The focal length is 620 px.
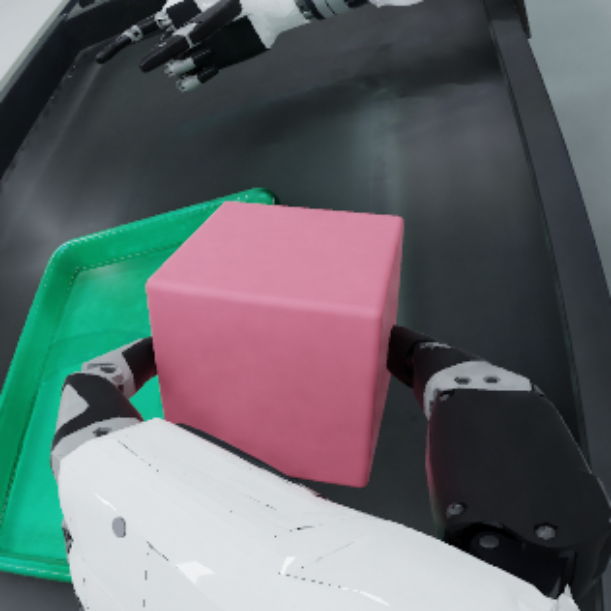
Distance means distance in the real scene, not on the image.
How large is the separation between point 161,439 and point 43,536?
1.349 feet

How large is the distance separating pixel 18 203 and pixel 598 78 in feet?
4.530

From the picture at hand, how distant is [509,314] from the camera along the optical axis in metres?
0.400

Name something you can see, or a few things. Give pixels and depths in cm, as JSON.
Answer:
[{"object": "pink block", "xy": [246, 308], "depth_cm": 14.6}]

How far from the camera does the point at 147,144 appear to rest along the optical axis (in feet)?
2.345

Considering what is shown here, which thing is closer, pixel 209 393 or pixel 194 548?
pixel 194 548

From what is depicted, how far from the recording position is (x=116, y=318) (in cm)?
54.9

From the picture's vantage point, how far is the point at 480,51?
56.7 centimetres

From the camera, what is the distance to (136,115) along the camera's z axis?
2.539ft

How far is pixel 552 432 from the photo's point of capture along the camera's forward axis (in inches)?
4.71

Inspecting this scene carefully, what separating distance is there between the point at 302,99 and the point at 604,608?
563mm

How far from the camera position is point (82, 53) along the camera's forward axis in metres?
1.021

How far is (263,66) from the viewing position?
2.342 ft

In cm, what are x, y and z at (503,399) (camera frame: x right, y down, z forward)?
(4.3, 2.2, 13.2)

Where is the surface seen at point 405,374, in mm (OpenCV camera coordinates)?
(27, 19, 170)

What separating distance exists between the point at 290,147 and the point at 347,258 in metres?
0.459

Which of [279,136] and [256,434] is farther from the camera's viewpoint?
[279,136]

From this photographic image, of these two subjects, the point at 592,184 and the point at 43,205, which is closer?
the point at 43,205
